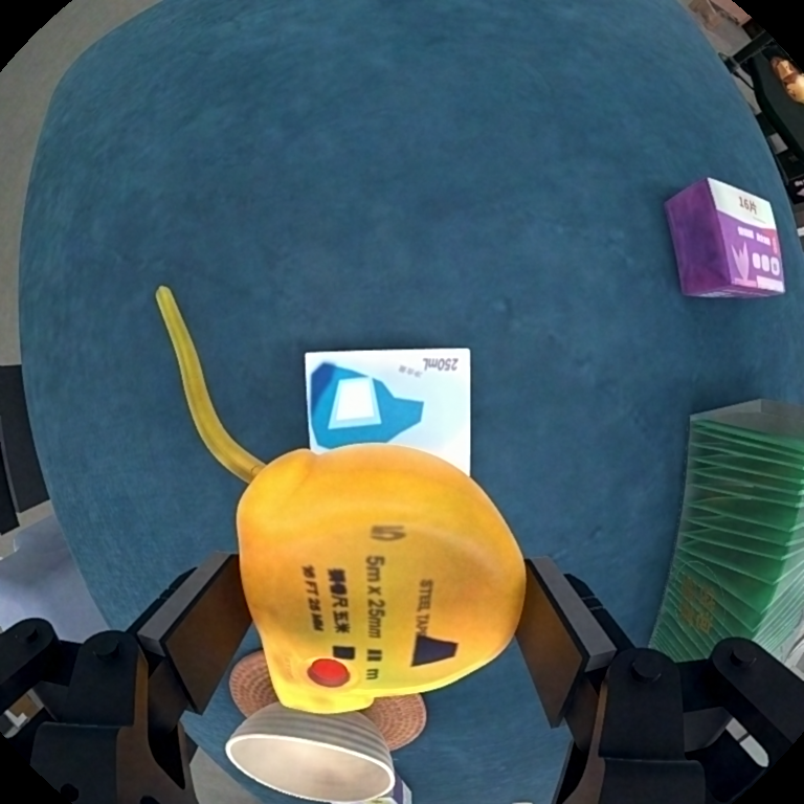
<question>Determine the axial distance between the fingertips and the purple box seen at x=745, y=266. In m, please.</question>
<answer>0.058 m.</answer>
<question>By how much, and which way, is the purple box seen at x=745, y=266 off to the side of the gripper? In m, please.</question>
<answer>Right 0.198 m.</answer>
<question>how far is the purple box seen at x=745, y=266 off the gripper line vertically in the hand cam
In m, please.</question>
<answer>Up 0.118 m.</answer>
